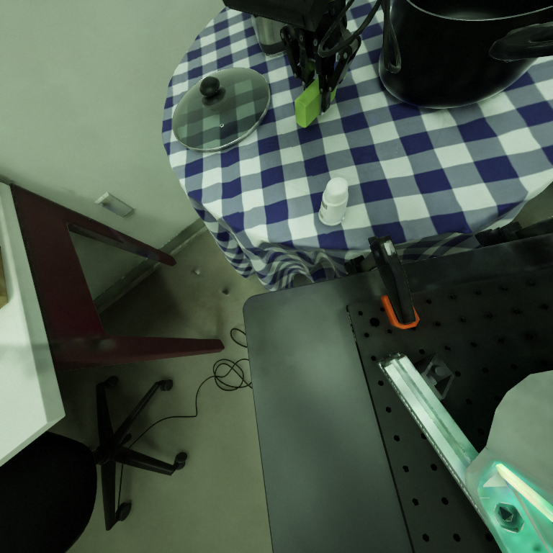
Operator: Distance from camera to the green bottle @ <310, 103>: does it exceed 60 cm?
Robot: no
Operator: Would you say the point at <274, 83> lies more than 20 cm from where the camera is?
Robot: yes
Operator: Estimate how far the desk chair @ <49, 497> lies from the white shaker @ <339, 185> in the physical scene. No need to be exact.
Robot: 126 cm
Operator: Which is nearer in depth, the white shaker @ <339, 185> or the desk chair @ <49, 497>?
Robot: the white shaker
Operator: I'd like to know which is nearer the camera: the point at <235, 366> or the point at <469, 177>.
Robot: the point at <469, 177>
Operator: The point at <399, 543> is how far from the camera? No need to be exact.
Robot: 17 cm
Operator: Is the camera closer to the point at <144, 2> than to the point at <130, 281>?
Robot: yes
